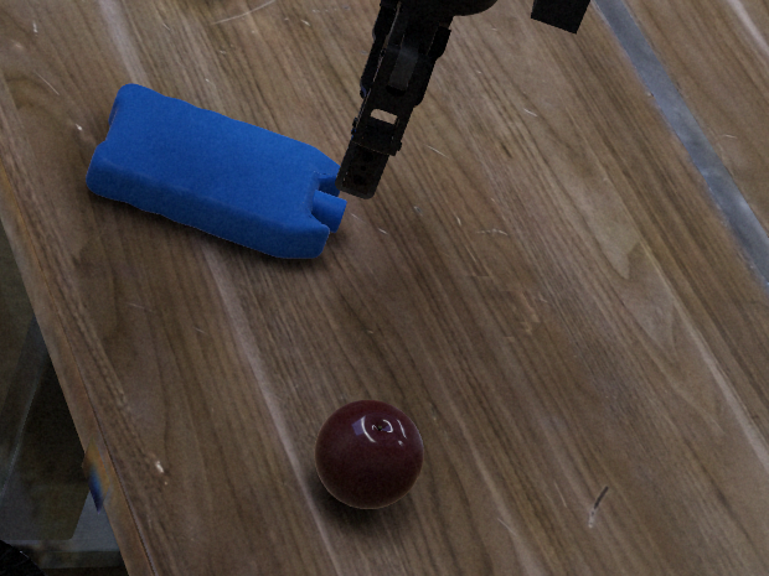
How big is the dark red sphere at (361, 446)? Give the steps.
Real size ≈ 5.5 cm
Edges: (330, 415), (407, 492)
Size in pixels = √((407 − 330)² + (492 − 415)²) = 109 px
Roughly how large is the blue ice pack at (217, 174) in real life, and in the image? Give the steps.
Real size ≈ 13.7 cm
Edges: (106, 135), (342, 218)
Size in pixels = √((342 − 106)² + (218 − 135)²) = 250 px
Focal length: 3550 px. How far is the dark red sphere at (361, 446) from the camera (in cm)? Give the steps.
Distance = focal length × real size / size in pixels = 3550 × 5.5 / 109 = 179.1 cm
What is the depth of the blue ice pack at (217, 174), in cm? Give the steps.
Distance = focal length × real size / size in pixels = 3550 × 13.7 / 250 = 194.5 cm
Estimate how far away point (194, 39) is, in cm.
208.1
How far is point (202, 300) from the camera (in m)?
1.889
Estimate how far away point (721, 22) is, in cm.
227.5
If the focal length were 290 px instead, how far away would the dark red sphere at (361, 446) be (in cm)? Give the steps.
Distance = focal length × real size / size in pixels = 290 × 5.5 / 109 = 14.6 cm
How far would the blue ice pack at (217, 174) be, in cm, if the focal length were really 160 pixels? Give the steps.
Distance = focal length × real size / size in pixels = 160 × 13.7 / 250 = 8.8 cm
